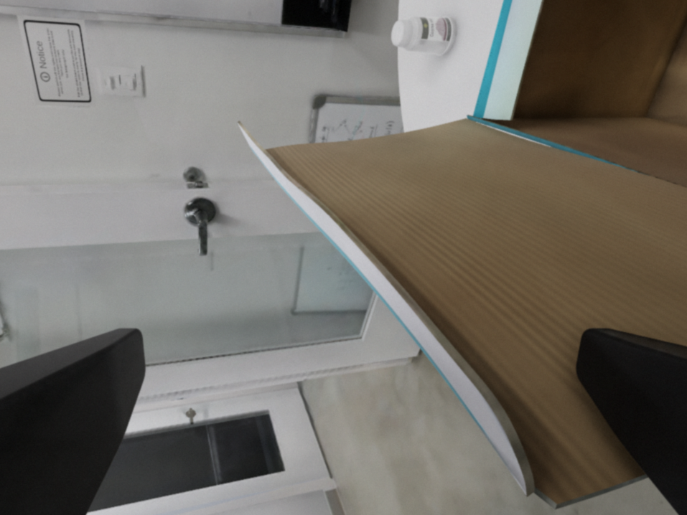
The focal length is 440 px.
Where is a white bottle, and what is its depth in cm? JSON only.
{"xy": [444, 33], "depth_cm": 54.4}
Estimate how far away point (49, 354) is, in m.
0.068
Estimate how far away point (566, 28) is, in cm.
28.4
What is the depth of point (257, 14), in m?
1.228
